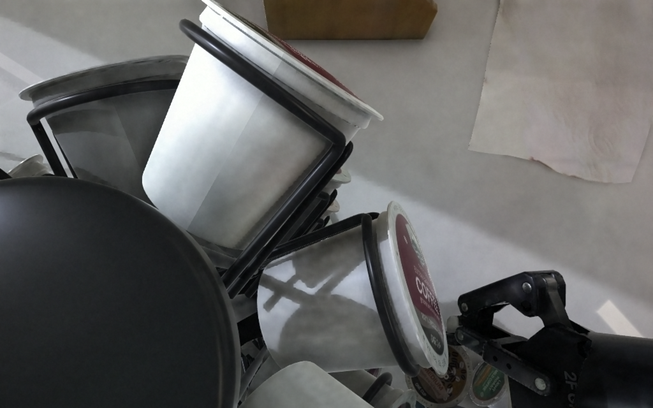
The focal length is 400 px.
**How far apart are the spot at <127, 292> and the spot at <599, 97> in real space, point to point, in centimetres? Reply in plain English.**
approx 53.5cm

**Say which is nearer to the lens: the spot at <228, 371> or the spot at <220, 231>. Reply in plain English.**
The spot at <228, 371>, it seems.

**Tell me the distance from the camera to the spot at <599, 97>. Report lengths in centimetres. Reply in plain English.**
45.0cm.

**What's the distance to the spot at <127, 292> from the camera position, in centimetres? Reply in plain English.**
Close to 6.0cm.

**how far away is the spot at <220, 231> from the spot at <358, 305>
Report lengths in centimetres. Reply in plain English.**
My estimate is 3.9cm.

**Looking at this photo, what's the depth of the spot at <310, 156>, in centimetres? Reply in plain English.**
Estimated at 8.7cm.

